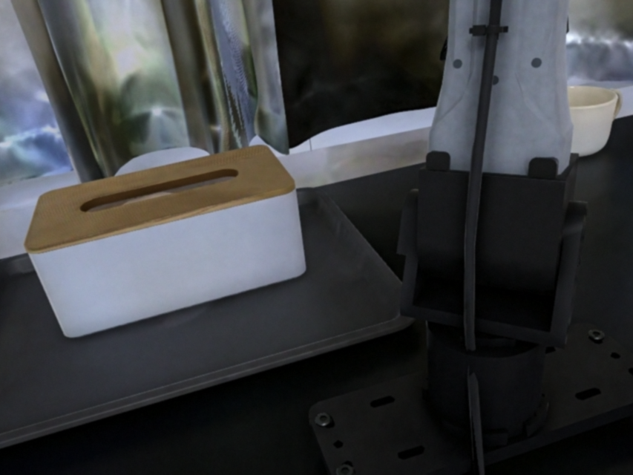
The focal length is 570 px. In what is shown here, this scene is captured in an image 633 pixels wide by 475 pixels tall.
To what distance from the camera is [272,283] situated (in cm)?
51.4

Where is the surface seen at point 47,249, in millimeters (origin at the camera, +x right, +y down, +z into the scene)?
(-207, 9, 433)

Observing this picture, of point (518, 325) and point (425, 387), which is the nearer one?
point (518, 325)

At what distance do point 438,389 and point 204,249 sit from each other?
23.8 cm

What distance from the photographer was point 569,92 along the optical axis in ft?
2.349

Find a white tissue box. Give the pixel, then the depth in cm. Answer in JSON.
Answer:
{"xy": [119, 268], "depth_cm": 45.9}

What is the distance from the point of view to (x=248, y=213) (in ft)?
1.550

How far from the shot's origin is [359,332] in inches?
16.30

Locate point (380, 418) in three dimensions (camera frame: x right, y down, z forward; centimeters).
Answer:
(3.7, 10.5, 33.1)

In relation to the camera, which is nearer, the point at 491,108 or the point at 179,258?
the point at 491,108

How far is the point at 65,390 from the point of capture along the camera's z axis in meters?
0.421

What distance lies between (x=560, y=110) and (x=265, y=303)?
302mm

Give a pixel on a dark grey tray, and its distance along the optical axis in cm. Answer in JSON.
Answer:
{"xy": [12, 316], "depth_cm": 51.9}

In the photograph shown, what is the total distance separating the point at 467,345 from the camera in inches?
11.30

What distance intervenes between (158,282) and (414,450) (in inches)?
10.23

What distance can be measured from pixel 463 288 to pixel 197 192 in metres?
0.261

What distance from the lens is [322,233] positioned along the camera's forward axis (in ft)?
1.929

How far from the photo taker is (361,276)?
507mm

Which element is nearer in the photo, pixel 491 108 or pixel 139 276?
pixel 491 108
